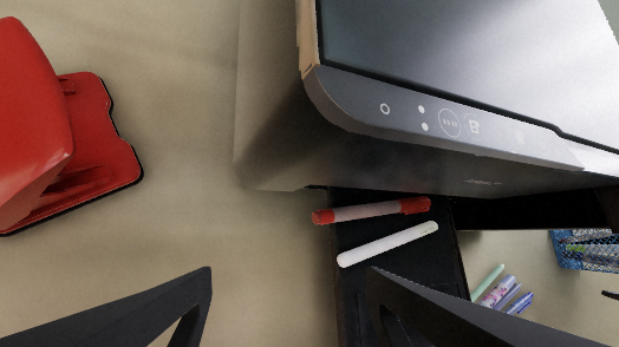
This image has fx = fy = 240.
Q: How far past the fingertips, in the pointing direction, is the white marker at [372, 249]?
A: 12.1cm.
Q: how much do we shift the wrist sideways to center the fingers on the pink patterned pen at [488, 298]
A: 25.8cm right.
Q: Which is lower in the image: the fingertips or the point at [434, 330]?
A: The point at [434, 330].
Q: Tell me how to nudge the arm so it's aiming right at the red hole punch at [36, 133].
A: 13.0cm left, 5.9cm up.
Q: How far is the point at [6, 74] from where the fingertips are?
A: 17.8cm.
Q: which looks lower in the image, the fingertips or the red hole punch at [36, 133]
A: The fingertips.
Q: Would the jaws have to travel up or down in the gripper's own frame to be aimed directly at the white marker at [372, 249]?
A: Down.
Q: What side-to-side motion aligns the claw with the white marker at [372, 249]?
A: 8.0cm right.
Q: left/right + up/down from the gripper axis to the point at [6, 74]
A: 14.8cm left, 9.0cm up.
